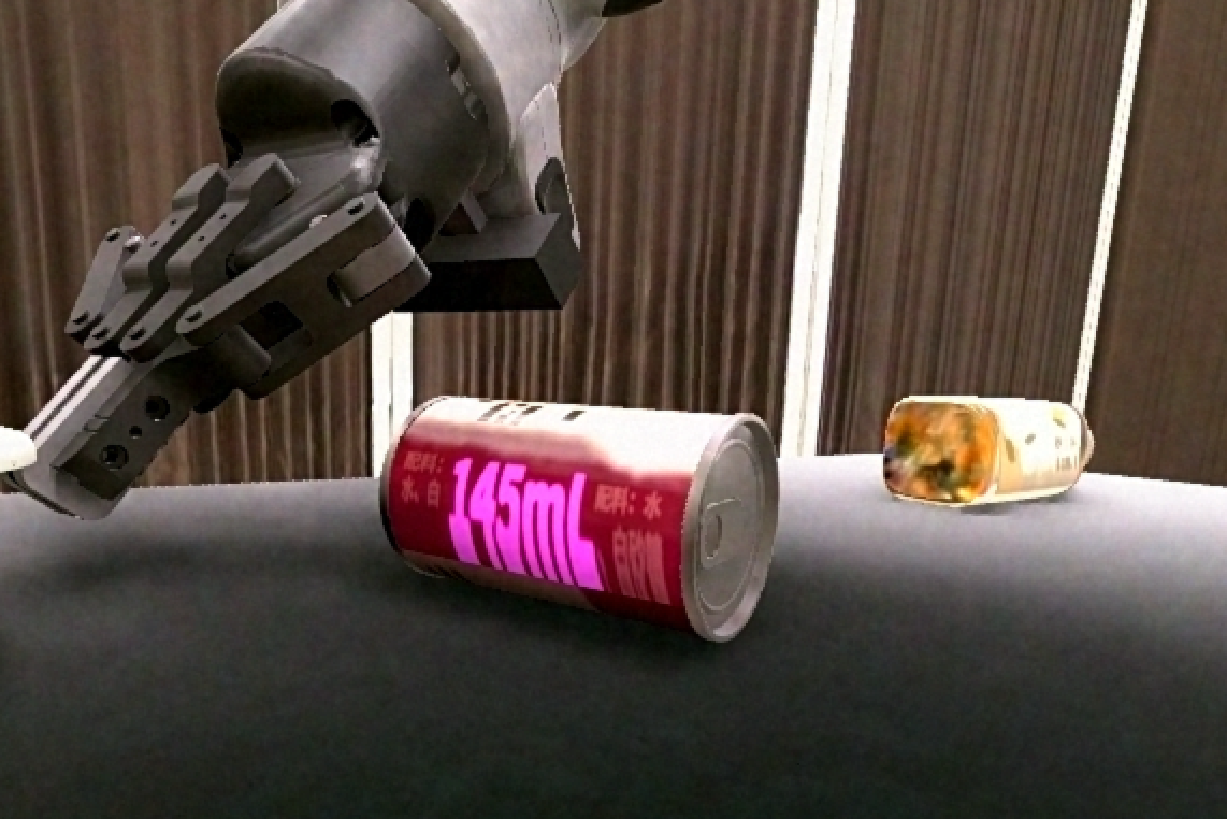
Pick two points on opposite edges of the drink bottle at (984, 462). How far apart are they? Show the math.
True size ~ 5.6 cm
Endpoints: (983, 502), (988, 398)
Size in the image = sqrt((988 - 983)**2 + (502 - 398)**2) = 104 px
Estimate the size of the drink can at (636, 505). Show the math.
True size ~ 10.0 cm
Endpoints: (388, 448), (775, 537)
Size in the image = sqrt((775 - 388)**2 + (537 - 448)**2) = 397 px
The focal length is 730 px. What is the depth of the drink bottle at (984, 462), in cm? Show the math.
Depth = focal length * true size / size in the image = 730 * 5.6 / 104 = 39.3 cm
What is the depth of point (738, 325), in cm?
94.7
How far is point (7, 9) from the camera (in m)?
0.630
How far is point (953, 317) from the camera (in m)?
1.049
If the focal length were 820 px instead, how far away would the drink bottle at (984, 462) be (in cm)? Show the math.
Depth = focal length * true size / size in the image = 820 * 5.6 / 104 = 44.2 cm
